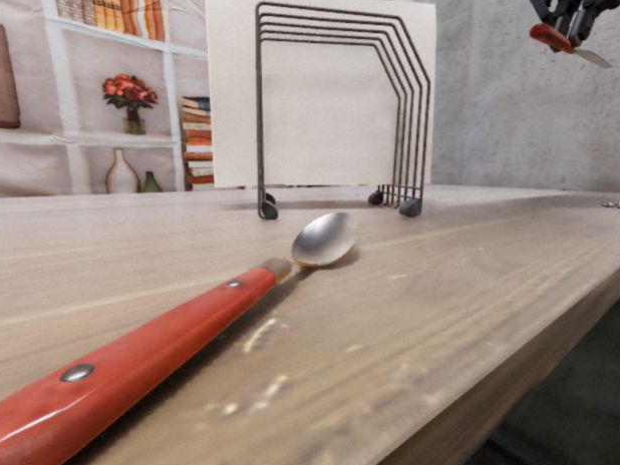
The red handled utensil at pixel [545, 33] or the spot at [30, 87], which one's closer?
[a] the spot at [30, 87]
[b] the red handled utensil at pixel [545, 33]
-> b
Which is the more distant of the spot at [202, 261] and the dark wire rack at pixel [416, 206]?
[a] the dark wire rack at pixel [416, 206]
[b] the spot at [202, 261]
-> a
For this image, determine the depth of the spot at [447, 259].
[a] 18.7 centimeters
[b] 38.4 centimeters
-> a
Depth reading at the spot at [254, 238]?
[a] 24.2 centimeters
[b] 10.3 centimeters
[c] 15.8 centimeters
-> a
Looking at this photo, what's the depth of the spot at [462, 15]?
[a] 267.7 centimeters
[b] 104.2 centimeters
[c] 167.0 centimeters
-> b
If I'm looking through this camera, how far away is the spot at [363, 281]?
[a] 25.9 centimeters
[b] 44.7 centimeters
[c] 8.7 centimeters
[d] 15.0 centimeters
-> d
